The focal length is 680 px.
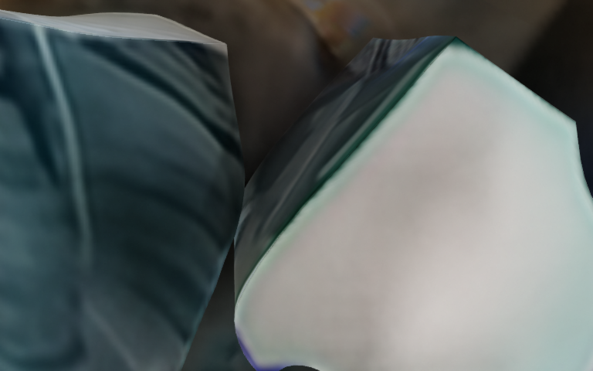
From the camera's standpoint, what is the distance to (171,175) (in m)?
0.214

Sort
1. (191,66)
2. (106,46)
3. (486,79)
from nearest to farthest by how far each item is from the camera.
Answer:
1. (486,79)
2. (106,46)
3. (191,66)

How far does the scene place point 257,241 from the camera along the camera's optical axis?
0.669ft

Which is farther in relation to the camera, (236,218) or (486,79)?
(236,218)

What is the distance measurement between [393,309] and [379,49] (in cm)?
10.0

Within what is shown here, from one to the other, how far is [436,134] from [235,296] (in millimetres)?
75

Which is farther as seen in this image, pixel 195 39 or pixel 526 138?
pixel 195 39

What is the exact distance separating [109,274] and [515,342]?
11.7cm

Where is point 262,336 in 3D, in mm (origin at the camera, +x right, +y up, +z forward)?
(-10, -42, 189)

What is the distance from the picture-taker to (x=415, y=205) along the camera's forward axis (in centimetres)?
17.5

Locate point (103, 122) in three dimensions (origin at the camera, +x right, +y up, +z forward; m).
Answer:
(-0.056, 0.018, 0.196)

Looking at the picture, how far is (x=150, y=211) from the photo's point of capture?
21.0cm

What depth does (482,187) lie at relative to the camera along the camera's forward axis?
0.175 m

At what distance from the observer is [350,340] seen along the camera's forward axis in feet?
0.608

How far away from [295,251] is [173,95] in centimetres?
6.9

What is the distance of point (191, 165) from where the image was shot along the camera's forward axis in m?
0.220

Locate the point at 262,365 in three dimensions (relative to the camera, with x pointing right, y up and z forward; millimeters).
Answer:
(-9, -51, 191)

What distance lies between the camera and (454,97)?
0.550 ft

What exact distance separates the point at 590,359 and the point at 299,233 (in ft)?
0.286

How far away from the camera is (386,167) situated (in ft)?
0.564

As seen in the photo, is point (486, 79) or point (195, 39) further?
point (195, 39)

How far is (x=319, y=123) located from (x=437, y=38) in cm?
6.6

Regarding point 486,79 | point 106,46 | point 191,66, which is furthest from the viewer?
point 191,66
